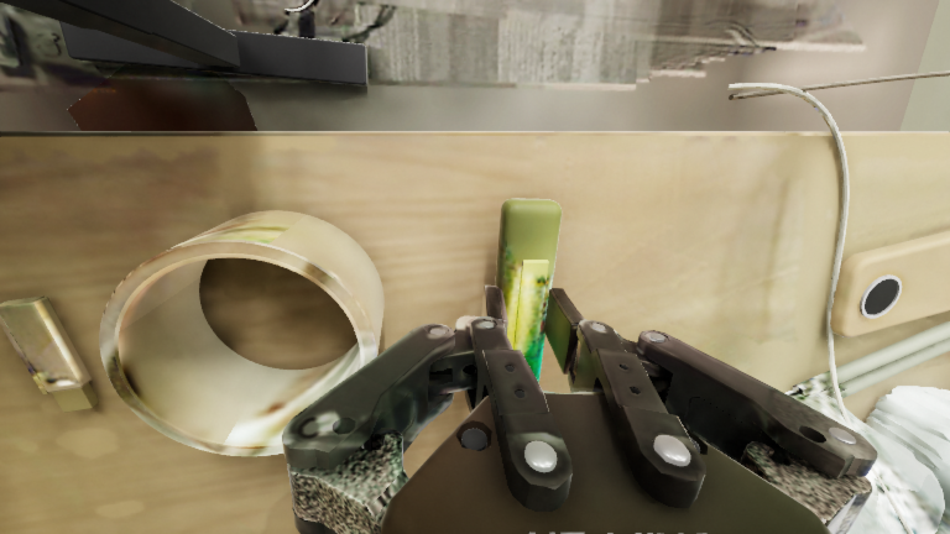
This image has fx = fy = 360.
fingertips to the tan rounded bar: 24.8 centimetres
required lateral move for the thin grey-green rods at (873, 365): Right
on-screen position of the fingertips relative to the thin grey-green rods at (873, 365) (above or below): Above
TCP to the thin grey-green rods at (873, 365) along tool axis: 5.3 centimetres
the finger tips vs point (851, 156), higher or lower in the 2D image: Lower
